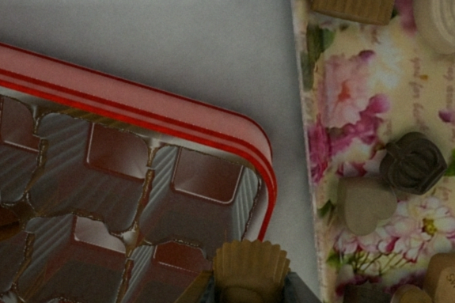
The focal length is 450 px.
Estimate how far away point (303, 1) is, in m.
0.178
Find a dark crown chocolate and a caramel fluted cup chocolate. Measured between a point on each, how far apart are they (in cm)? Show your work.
Dark crown chocolate: at (407, 161), depth: about 20.1 cm
Caramel fluted cup chocolate: at (260, 285), depth: about 12.9 cm
Gap in the image plane: about 7.9 cm
Depth gap = 20.1 - 12.9 = 7.2 cm
Distance = sqrt(gap in the image plane^2 + depth gap^2) = sqrt(7.9^2 + 7.2^2) = 10.7 cm
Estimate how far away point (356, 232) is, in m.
0.212
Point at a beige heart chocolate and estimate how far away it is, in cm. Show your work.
Location: (358, 197)
Edges: (337, 206), (397, 206)
Apparent size = 397 - 337 = 60 px
Real size: about 2.8 cm
Distance from the camera = focal length * real size / apparent size = 450 * 2.8 / 60 = 21.0 cm
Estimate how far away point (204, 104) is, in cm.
20.6
